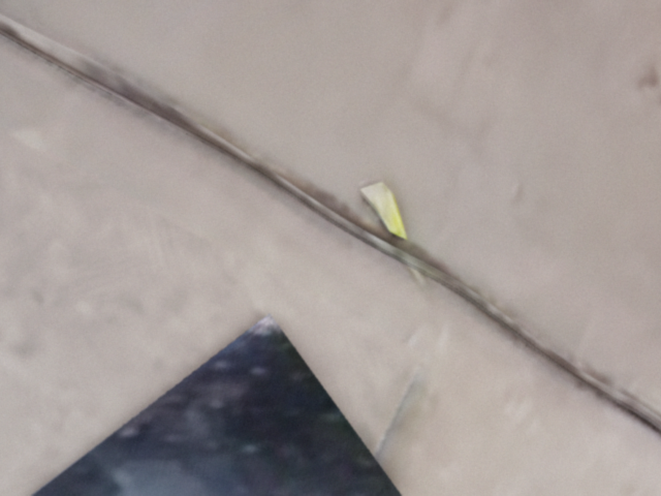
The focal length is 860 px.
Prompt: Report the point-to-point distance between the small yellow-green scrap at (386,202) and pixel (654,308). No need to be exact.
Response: About 17 centimetres.

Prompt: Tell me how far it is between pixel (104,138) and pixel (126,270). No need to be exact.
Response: About 7 centimetres.

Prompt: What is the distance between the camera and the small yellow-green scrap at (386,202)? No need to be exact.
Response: About 47 centimetres.

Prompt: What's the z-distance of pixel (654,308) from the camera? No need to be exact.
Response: About 49 centimetres.

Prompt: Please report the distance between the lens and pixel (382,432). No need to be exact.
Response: About 45 centimetres.

